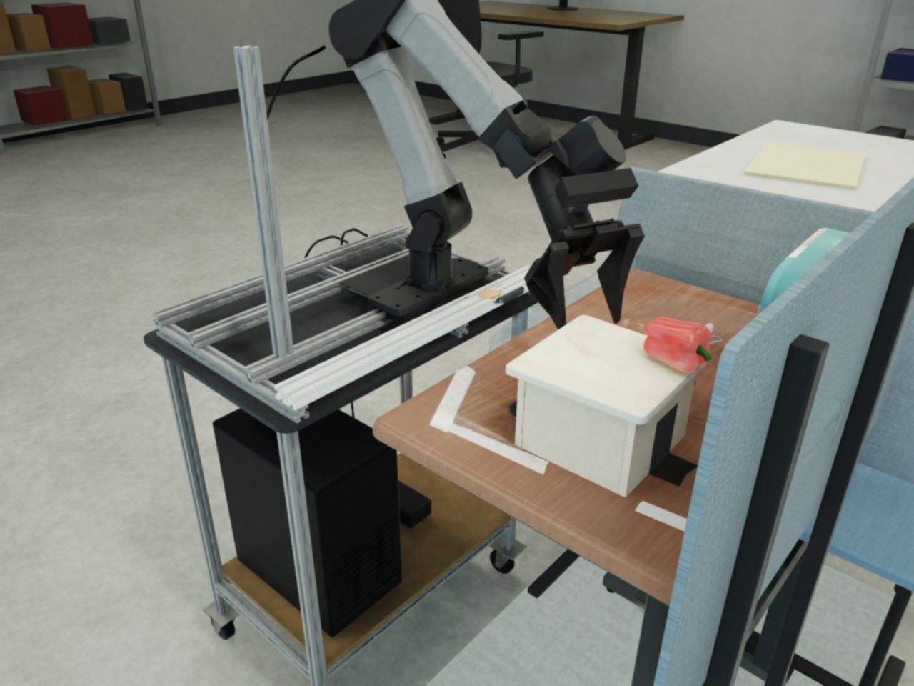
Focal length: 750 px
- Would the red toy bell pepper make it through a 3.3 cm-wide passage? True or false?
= False
